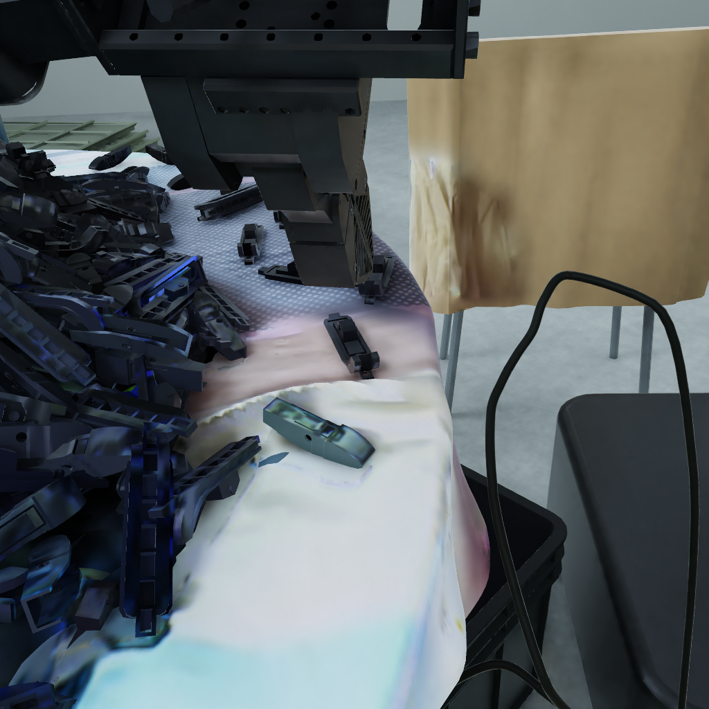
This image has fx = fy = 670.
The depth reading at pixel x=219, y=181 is 0.22 meters.
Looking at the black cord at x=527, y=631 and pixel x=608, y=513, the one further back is pixel x=608, y=513.
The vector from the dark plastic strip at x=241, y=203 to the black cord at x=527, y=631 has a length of 0.41 meters.
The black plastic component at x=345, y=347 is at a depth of 0.37 meters.
